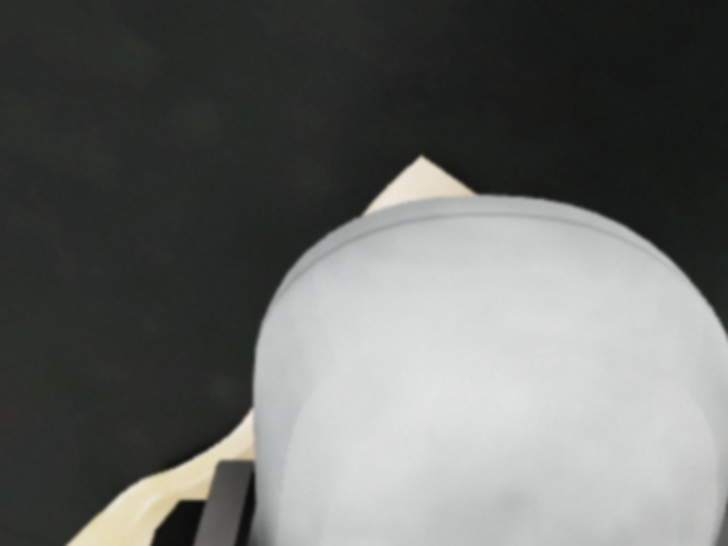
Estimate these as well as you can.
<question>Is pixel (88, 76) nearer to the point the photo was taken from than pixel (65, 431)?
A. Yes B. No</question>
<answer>A.</answer>
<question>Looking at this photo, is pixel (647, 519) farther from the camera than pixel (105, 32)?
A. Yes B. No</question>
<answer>B.</answer>
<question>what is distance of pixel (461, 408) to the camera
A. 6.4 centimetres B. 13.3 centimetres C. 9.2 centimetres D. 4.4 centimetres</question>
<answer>C.</answer>
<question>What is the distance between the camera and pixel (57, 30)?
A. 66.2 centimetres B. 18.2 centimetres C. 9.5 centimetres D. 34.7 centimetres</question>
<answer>B.</answer>
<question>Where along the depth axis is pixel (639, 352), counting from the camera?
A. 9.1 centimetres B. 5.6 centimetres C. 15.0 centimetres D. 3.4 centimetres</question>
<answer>A.</answer>
